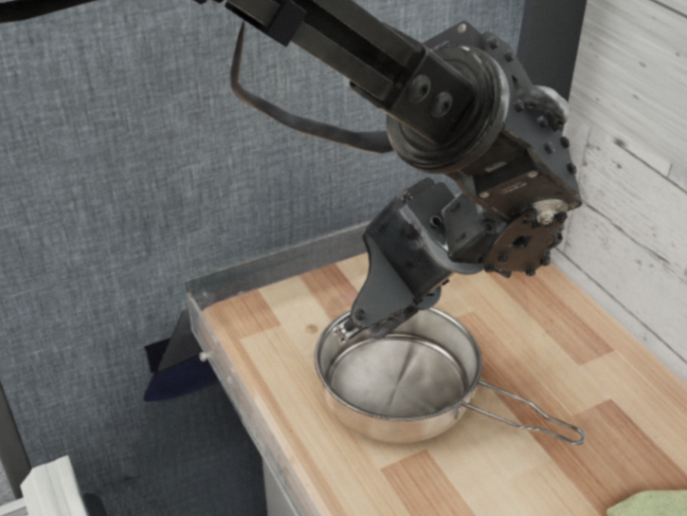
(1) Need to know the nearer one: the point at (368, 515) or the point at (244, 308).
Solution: The point at (368, 515)
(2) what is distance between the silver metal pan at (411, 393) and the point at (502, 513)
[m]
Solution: 0.094m
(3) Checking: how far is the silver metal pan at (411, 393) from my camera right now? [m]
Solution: 0.524m
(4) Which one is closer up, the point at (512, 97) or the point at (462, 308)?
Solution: The point at (512, 97)
